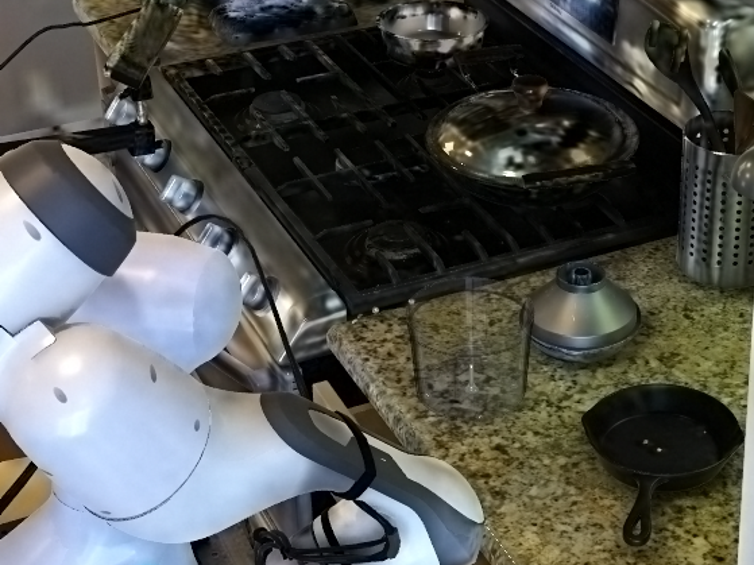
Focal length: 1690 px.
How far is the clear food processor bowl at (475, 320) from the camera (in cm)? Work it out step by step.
Real size ≈ 16.2 cm
Edges: (470, 277), (470, 422)
Size in pixels = 422 - 277 = 145 px
Distance from the camera = focal length * real size / size in pixels = 1690 * 16.2 / 145 = 188.8 cm
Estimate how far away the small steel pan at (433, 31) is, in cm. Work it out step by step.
Real size ≈ 15.2 cm
Edges: (382, 34), (484, 34)
Size in pixels = 484 - 382 = 102 px
Distance from the camera = focal length * real size / size in pixels = 1690 * 15.2 / 102 = 251.8 cm
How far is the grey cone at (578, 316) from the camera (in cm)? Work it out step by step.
Real size ≈ 11.1 cm
Edges: (545, 283), (615, 353)
Size in pixels = sqrt((615 - 545)^2 + (353 - 283)^2) = 99 px
Distance from the camera = focal length * real size / size in pixels = 1690 * 11.1 / 99 = 189.5 cm
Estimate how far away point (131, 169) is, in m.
2.47
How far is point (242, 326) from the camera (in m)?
2.09
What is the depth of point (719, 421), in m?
1.75
